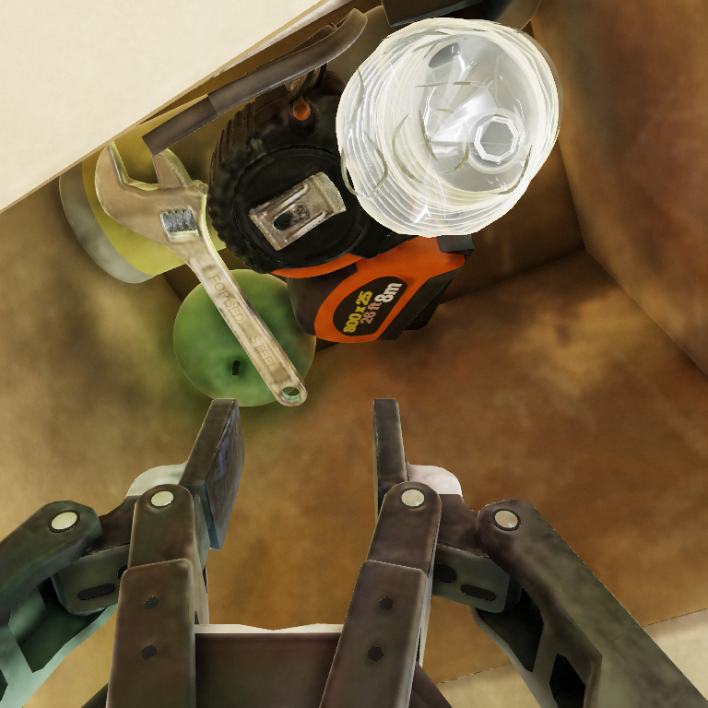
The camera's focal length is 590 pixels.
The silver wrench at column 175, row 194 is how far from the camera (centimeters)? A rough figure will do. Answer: That's 24 centimeters.
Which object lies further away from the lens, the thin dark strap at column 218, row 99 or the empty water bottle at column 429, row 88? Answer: The empty water bottle is the more distant one.
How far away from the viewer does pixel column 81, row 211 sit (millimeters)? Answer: 255 millimeters from the camera.
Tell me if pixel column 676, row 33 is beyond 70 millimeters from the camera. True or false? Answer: true
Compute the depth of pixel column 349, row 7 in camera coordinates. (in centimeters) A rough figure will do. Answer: About 27 centimeters from the camera.
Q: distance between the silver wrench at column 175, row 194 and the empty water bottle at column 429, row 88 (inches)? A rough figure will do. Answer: That's roughly 5 inches.
